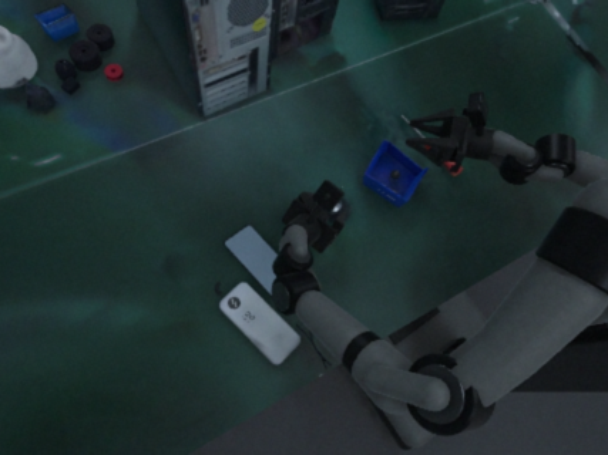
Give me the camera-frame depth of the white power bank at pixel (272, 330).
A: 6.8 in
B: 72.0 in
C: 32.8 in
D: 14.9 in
C
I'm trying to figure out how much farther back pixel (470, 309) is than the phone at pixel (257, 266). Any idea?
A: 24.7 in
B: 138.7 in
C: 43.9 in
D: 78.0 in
A
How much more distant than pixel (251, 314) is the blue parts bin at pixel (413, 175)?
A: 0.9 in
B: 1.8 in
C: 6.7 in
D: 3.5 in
C
